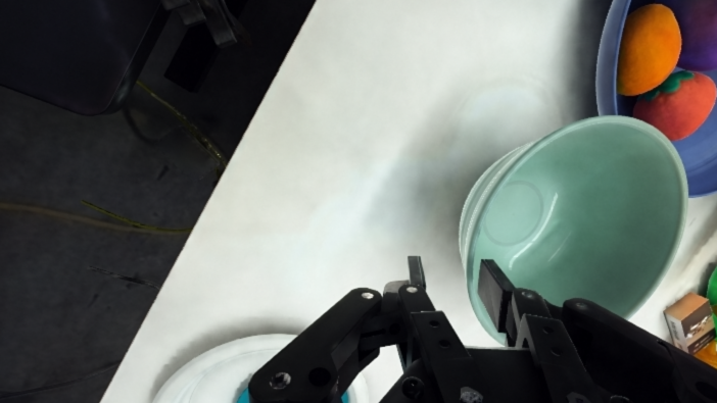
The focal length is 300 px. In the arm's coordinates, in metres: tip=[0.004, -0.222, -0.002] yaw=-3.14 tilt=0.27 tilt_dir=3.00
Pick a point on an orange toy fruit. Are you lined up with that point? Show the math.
Orange toy fruit: at (651, 30)
Where the gripper would land: (405, 219)
Gap right in the picture ≈ 0.152 m
Gap up in the picture ≈ 0.147 m
Picture right, in the arm's axes = (cos(yaw), sin(yaw)) = (cos(-3.14), sin(-3.14)) = (-1.000, -0.002)
Picture up, in the arm's axes = (-sin(yaw), cos(yaw)) = (0.002, -1.000)
Move = gap right × picture right + gap up × picture up = 0.152 × (-1.000, -0.002) + 0.147 × (0.002, -1.000) = (-0.152, -0.147) m
Goal = tip + move = (0.004, -0.222) + (-0.152, -0.147) = (-0.148, -0.369) m
Length of the move = √((-0.152)² + (-0.147)²) = 0.211 m
Lined up (within 0.02 m)? 0.211 ≥ 0.02, so no
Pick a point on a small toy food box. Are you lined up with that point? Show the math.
Small toy food box: at (685, 330)
Where the gripper would land: (405, 219)
Gap right in the picture ≈ 0.361 m
Gap up in the picture ≈ -0.151 m
Picture right, in the arm's axes = (cos(yaw), sin(yaw)) = (cos(-3.14), sin(-3.14)) = (-1.000, -0.002)
Picture up, in the arm's axes = (-sin(yaw), cos(yaw)) = (0.002, -1.000)
Move = gap right × picture right + gap up × picture up = 0.361 × (-1.000, -0.002) + (-0.151) × (0.002, -1.000) = (-0.361, 0.150) m
Goal = tip + move = (0.004, -0.222) + (-0.361, 0.150) = (-0.357, -0.072) m
Length of the move = √((-0.361)² + 0.150²) = 0.391 m
Lined up (within 0.02 m)? 0.391 ≥ 0.02, so no
